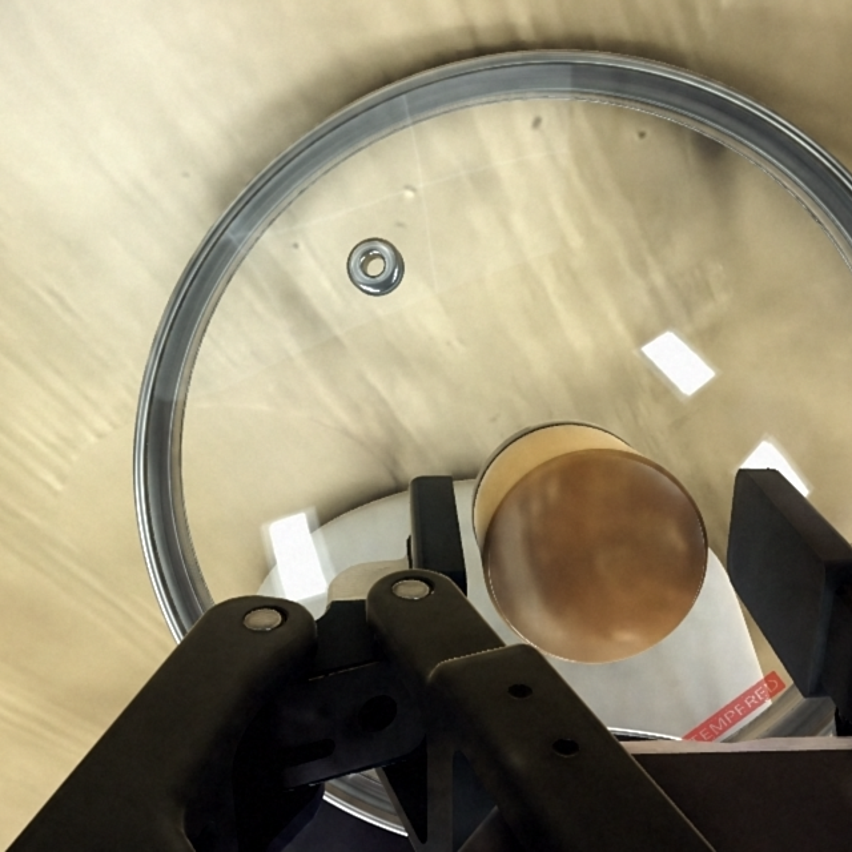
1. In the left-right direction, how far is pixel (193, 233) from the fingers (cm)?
Close to 7.9 cm left.
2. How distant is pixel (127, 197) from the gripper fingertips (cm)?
11.9 cm from the fingertips.
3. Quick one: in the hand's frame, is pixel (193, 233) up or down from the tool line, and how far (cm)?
Go 4.1 cm up.
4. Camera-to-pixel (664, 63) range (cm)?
It's about 18.1 cm away.
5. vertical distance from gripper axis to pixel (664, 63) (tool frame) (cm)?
Estimate: 7.6 cm up.
